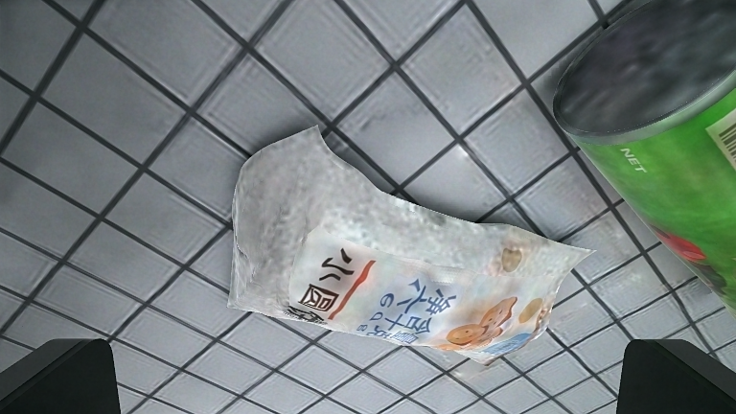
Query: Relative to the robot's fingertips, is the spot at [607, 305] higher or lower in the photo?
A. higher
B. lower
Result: A. higher
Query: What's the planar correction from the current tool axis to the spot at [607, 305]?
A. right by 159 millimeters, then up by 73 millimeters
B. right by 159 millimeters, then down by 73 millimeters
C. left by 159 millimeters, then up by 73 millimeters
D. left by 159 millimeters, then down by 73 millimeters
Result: B. right by 159 millimeters, then down by 73 millimeters
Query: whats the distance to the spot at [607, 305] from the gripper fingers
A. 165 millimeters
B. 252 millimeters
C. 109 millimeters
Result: B. 252 millimeters
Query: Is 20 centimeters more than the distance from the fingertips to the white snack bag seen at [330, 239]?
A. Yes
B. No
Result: A. Yes
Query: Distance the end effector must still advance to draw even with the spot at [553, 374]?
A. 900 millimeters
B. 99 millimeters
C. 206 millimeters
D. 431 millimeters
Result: C. 206 millimeters
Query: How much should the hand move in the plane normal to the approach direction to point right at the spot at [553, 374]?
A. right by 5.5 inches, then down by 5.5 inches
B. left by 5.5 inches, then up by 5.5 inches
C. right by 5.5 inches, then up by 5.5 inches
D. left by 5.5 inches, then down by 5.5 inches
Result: A. right by 5.5 inches, then down by 5.5 inches
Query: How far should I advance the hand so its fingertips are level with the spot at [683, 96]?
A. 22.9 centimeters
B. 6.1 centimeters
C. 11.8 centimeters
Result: B. 6.1 centimeters
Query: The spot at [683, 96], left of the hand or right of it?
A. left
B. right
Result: B. right
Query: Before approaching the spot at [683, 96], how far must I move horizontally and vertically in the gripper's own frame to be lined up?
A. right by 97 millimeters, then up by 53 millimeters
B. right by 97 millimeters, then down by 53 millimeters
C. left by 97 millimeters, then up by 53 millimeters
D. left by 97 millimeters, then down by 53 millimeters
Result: A. right by 97 millimeters, then up by 53 millimeters
